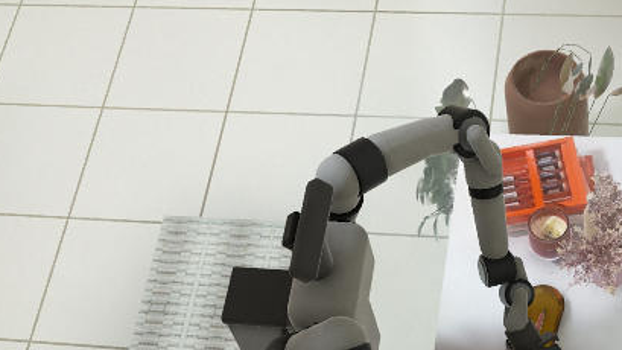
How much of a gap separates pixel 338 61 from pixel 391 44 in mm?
176

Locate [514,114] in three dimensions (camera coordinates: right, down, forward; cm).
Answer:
(53.4, -15.7, 352.0)

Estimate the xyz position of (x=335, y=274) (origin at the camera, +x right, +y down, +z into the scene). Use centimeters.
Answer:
(4.1, 16.7, 226.3)

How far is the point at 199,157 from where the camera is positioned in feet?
13.599

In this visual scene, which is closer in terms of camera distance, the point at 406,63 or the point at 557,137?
the point at 557,137

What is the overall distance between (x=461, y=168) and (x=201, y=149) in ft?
4.613

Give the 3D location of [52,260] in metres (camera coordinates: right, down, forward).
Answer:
(-0.763, 0.254, 4.035)

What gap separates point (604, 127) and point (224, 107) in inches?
46.21

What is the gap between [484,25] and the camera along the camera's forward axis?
13.863ft

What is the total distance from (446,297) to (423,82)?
1.489m

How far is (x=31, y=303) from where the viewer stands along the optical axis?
13.016 ft

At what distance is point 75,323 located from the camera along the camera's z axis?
3.903 m

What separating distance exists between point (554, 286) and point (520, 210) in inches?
6.64

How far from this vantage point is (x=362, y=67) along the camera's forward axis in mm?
4221

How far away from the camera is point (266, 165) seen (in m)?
4.083

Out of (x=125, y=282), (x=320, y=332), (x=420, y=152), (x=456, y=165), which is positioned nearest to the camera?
(x=320, y=332)

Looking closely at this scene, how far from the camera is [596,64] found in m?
4.063

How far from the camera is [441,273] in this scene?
3770mm

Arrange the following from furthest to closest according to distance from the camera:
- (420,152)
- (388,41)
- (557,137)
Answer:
(388,41) > (557,137) > (420,152)

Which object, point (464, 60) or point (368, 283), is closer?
point (368, 283)

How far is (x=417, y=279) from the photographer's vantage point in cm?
377.4

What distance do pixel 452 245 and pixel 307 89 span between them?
148.7cm
